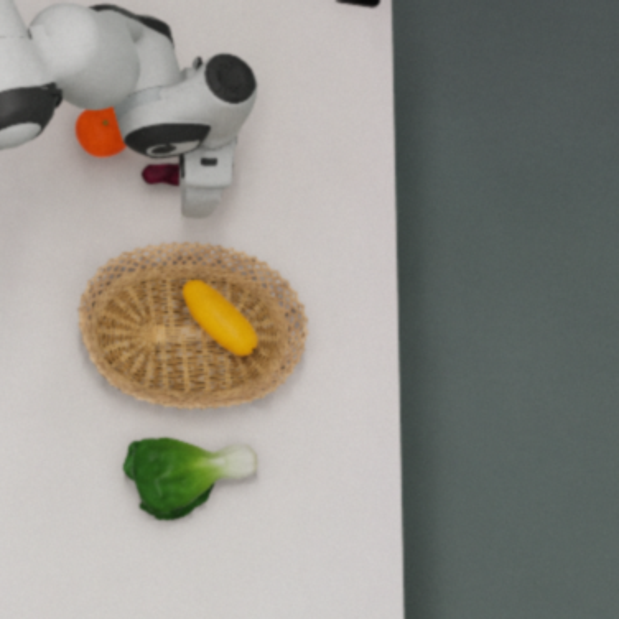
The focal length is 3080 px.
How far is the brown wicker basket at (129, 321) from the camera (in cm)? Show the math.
Physical size: about 30.7 cm
Edges: (79, 325), (306, 325)
Size in the image = 306 - 79 = 227 px
Distance = focal length * physical size / size in the image = 3080 * 30.7 / 227 = 416.5 cm
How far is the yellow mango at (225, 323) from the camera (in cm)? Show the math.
Physical size: about 12.9 cm
Edges: (186, 284), (253, 352)
Size in the image = sqrt((253 - 186)^2 + (352 - 284)^2) = 95 px
Distance = focal length * physical size / size in the image = 3080 * 12.9 / 95 = 418.2 cm
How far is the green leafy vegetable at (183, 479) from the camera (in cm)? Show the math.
Physical size: about 15.2 cm
Edges: (128, 479), (241, 479)
Size in the image = 241 - 128 = 113 px
Distance = focal length * physical size / size in the image = 3080 * 15.2 / 113 = 414.3 cm
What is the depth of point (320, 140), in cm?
429.7
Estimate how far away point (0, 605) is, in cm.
397.8
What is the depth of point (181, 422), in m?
4.119
